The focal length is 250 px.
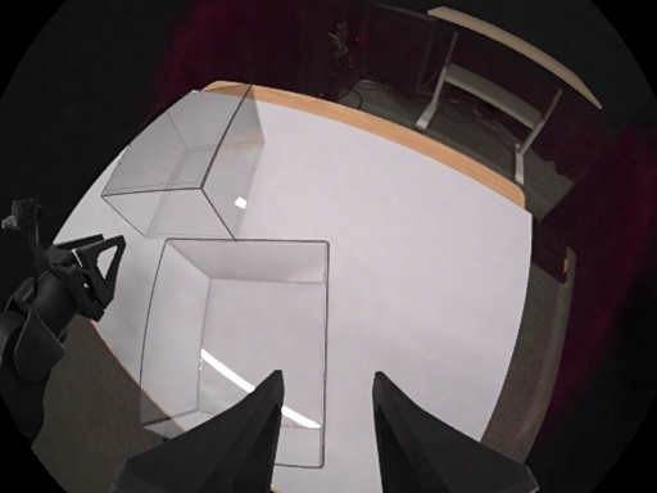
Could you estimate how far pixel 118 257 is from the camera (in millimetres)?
215

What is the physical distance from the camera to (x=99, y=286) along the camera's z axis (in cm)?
17.1

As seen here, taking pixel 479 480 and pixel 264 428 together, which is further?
pixel 264 428

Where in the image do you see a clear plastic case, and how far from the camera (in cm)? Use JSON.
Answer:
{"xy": [176, 163], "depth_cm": 20.9}

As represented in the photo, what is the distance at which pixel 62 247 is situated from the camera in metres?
0.161

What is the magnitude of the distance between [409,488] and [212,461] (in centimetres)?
7.0

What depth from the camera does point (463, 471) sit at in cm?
3.0

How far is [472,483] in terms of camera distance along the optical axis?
26 mm

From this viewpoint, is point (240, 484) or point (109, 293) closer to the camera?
point (240, 484)

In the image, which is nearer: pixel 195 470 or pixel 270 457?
pixel 195 470

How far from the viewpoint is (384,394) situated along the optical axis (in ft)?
0.247

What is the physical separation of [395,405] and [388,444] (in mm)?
26

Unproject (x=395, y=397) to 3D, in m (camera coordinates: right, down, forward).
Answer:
(0.022, 0.050, 0.069)

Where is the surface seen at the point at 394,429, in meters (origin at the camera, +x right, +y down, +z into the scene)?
(0.020, 0.057, 0.060)

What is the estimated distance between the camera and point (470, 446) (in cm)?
3.7

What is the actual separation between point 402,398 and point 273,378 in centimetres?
4.8

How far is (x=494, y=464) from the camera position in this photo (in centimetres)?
2.9

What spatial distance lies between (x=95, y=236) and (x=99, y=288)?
9.4cm
